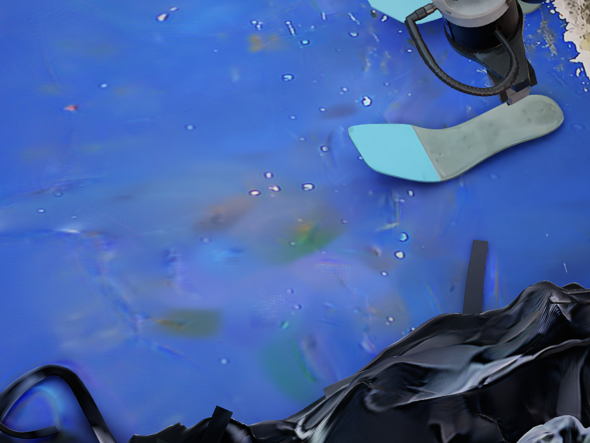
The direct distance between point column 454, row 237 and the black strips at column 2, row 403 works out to 0.50 m.
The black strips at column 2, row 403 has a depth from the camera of 2.10 m.
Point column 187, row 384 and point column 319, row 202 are 0.26 m apart.
